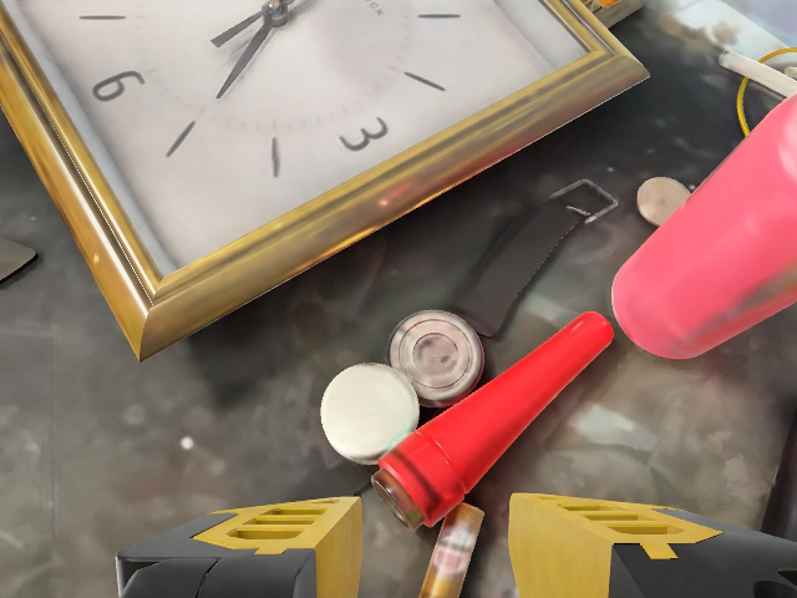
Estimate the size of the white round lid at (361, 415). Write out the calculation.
Actual size: about 3.9 cm
Opposite edges: (331, 443), (404, 377)
Size in pixels = sqrt((404 - 331)^2 + (443 - 377)^2) = 98 px
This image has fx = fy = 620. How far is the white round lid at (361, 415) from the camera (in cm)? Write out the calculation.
Depth = focal length * actual size / size in pixels = 620 * 3.9 / 98 = 24.7 cm
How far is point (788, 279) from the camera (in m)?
0.196
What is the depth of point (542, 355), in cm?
25.7
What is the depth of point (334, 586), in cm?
10.0
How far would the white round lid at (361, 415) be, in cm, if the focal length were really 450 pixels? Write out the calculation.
Depth = focal length * actual size / size in pixels = 450 * 3.9 / 98 = 17.9 cm
